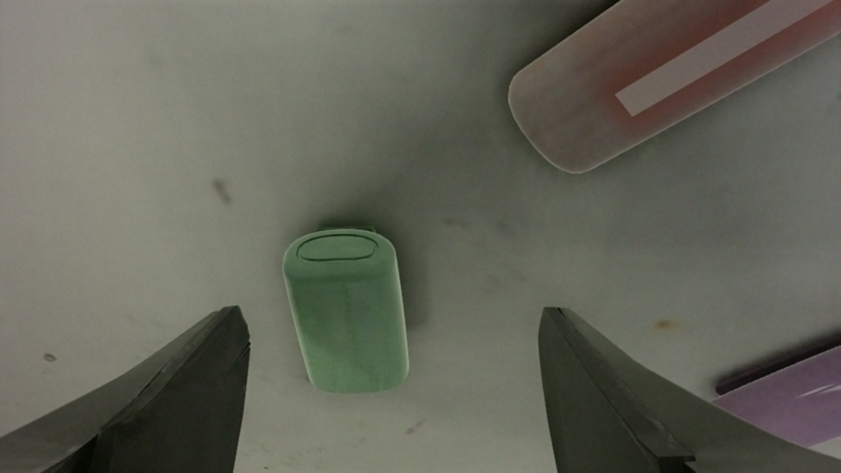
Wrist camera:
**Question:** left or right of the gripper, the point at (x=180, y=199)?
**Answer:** Left, I think.

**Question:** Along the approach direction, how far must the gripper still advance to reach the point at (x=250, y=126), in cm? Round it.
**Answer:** Something like 3cm.

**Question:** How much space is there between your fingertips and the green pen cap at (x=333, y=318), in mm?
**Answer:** The fingertips are 21mm from the green pen cap at (x=333, y=318).

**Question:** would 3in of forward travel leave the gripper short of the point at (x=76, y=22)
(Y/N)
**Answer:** N.

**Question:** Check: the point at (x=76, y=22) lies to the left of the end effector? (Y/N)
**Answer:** Y.

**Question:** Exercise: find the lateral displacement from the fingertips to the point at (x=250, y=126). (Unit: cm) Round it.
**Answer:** Around 3cm left.

